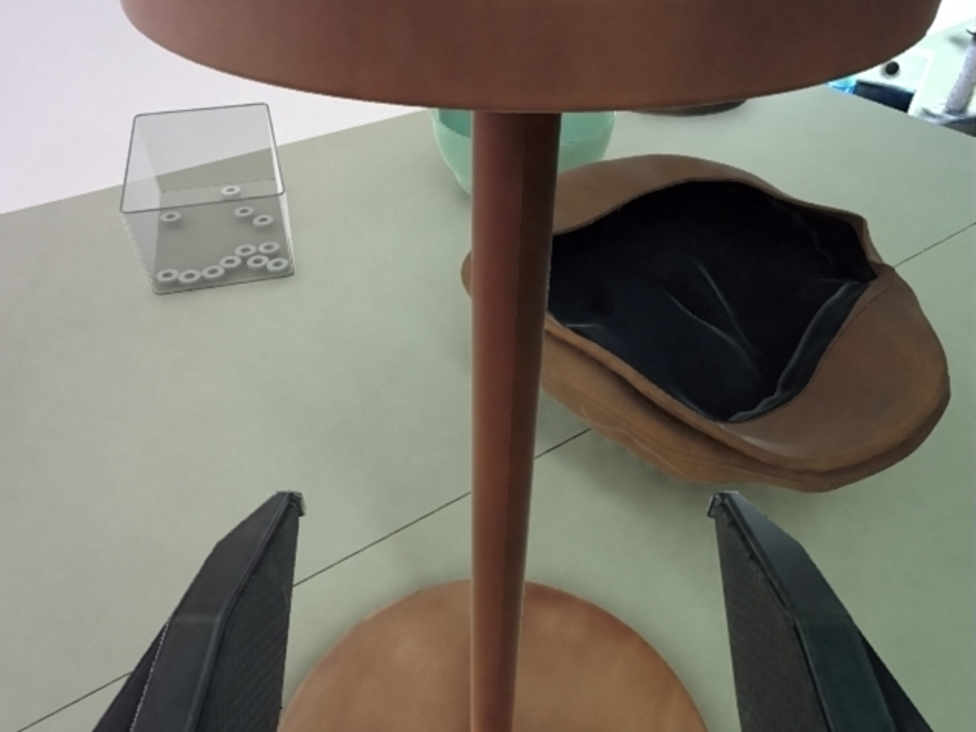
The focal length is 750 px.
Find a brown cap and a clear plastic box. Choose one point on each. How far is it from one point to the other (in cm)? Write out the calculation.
Brown cap: at (705, 372), depth ≈ 39.7 cm
Clear plastic box: at (208, 154), depth ≈ 55.2 cm
Gap in the image plane ≈ 35.6 cm
Depth gap = 55.2 - 39.7 = 15.5 cm
Total distance = √(gap in the image plane² + depth gap²) = √(35.6² + 15.5²) = 38.8 cm
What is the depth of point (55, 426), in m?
0.372
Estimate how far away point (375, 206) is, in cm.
54.9
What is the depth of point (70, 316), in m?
0.442
